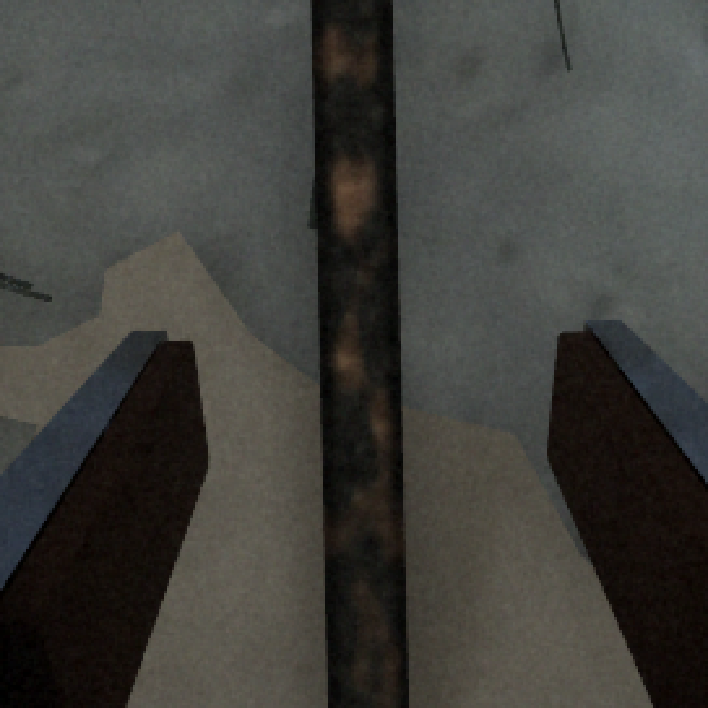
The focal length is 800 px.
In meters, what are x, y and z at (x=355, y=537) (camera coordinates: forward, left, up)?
(0.115, 0.000, -0.028)

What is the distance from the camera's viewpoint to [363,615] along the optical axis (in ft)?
0.372

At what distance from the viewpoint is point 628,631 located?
0.059m

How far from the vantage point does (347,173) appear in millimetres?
124

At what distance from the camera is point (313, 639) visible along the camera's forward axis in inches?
4.79

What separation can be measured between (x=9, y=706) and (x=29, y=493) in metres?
0.015

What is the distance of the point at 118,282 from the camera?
14.2 centimetres

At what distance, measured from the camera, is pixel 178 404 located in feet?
0.252

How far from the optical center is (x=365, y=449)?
117mm

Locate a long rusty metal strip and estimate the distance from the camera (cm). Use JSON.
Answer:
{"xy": [357, 186], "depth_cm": 12.3}

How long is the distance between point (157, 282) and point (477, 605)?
0.077 meters

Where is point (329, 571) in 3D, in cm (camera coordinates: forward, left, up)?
(11.4, 0.4, -3.3)

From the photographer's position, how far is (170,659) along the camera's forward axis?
12.1 cm
